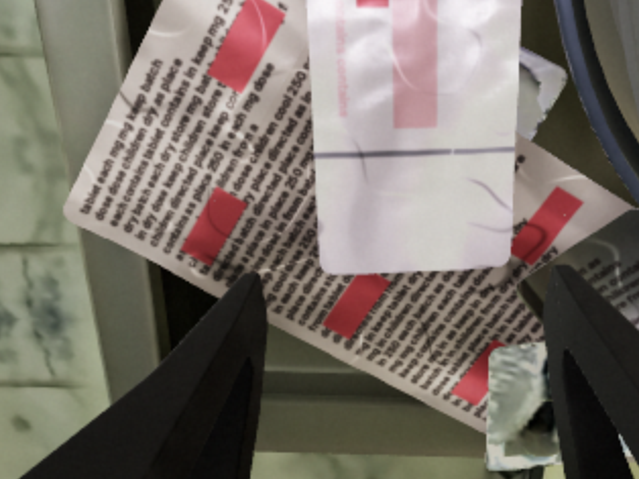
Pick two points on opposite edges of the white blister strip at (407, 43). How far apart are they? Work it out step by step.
Real span ≈ 4.2 cm
Endpoints: (309, 43), (518, 43)
Apparent span = 518 - 309 = 209 px
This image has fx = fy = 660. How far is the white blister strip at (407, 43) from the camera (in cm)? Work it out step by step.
Depth = focal length · real span / apparent span = 660 · 4.2 / 209 = 13.3 cm
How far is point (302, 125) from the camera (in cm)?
14.2
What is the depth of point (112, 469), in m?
0.070
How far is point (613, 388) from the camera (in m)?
0.088
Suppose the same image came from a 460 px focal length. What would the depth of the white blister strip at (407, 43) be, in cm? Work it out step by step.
Depth = focal length · real span / apparent span = 460 · 4.2 / 209 = 9.2 cm
